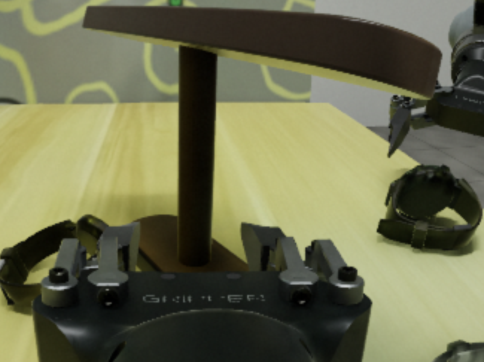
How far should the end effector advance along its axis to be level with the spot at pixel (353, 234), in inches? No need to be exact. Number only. 3
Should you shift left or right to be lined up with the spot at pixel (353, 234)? right
